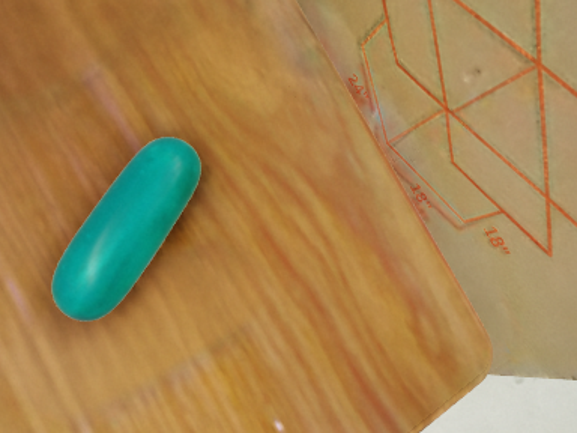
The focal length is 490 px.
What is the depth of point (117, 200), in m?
0.158
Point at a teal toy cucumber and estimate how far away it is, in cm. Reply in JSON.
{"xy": [83, 293], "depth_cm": 15.2}
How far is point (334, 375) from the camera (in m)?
0.187
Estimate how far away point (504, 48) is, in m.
0.182
